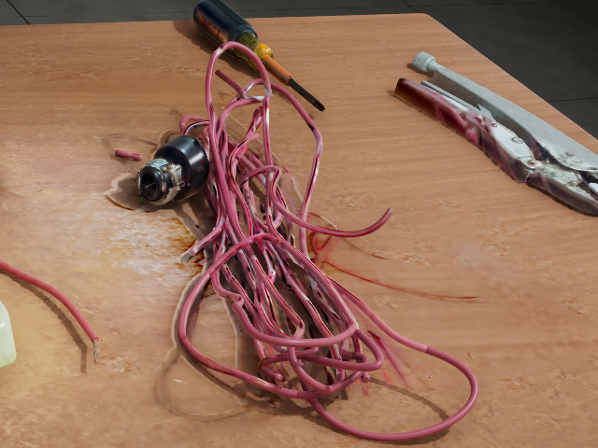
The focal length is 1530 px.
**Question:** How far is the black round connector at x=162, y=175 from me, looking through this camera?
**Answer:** approximately 83.7cm

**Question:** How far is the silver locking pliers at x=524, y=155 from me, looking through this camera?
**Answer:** approximately 98.7cm

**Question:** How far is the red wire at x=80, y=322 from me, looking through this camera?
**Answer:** approximately 72.7cm

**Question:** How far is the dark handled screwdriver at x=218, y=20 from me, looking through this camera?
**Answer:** approximately 105.0cm

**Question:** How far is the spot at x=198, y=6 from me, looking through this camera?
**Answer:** approximately 106.6cm

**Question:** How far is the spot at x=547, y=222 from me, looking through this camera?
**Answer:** approximately 93.8cm

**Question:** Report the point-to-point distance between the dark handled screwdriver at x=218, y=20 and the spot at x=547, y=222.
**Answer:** approximately 27.4cm

